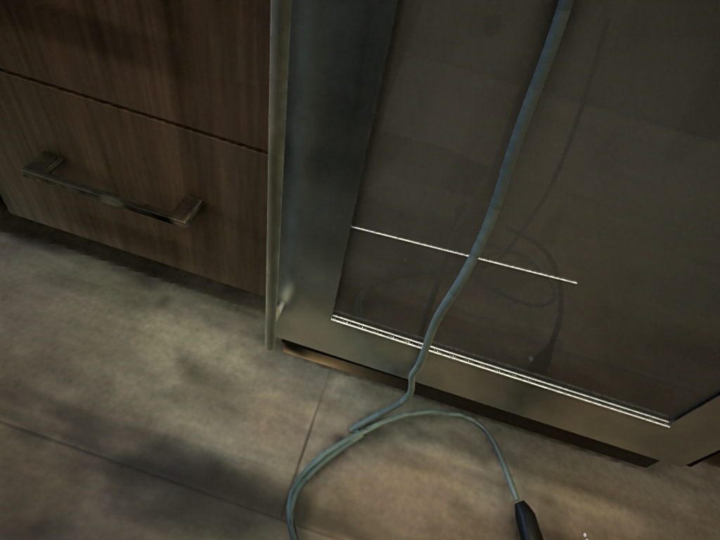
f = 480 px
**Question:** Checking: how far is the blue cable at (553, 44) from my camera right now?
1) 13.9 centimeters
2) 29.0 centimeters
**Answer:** 2

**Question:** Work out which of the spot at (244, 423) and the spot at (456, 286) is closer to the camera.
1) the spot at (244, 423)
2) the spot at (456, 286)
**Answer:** 2

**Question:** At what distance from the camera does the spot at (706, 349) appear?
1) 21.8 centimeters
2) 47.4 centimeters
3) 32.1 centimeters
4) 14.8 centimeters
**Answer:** 2

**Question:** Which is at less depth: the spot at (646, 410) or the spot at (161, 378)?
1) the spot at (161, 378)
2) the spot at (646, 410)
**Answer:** 2

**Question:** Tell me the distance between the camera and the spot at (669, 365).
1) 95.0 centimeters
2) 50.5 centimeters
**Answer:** 2

